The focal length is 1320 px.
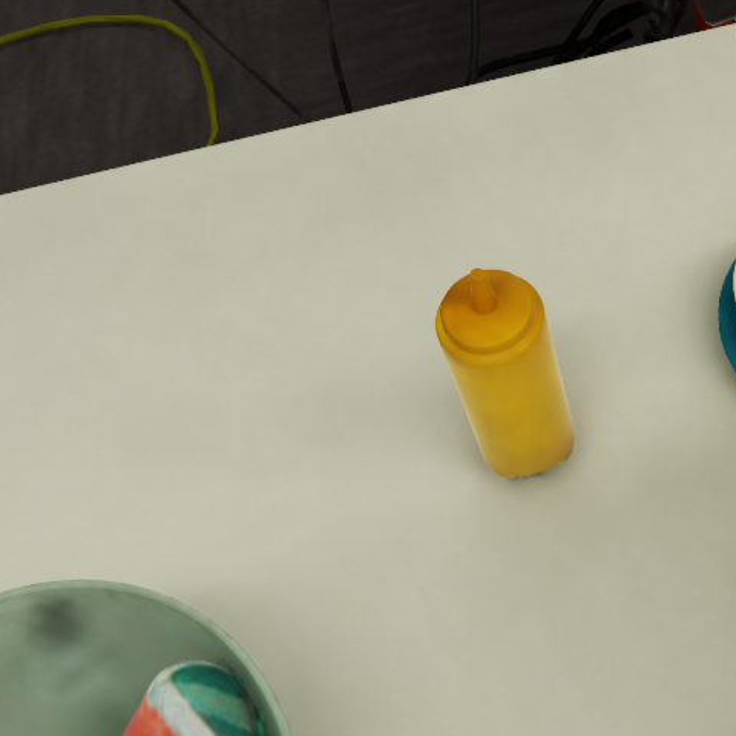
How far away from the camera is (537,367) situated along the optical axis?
44.0 centimetres

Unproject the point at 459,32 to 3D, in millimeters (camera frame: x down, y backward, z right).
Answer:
(-444, -1720, 120)

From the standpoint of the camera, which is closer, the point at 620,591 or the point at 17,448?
the point at 620,591

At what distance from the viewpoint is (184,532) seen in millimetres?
528

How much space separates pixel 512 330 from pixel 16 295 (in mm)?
280

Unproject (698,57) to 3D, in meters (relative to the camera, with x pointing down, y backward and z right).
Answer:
(-0.143, -0.589, 0.152)

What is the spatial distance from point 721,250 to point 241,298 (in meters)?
0.207

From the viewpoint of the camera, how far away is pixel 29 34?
191.1 cm

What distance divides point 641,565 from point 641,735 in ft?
0.197

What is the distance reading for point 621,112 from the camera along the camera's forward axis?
1.913ft

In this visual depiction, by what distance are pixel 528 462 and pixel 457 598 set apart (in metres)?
0.055

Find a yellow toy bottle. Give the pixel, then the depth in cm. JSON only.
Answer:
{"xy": [520, 410], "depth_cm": 45.4}

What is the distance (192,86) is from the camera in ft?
5.863

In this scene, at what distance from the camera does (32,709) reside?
0.456 meters

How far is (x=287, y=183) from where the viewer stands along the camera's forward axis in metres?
0.610

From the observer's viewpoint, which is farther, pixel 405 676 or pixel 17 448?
pixel 17 448

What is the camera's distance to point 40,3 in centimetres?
195.6
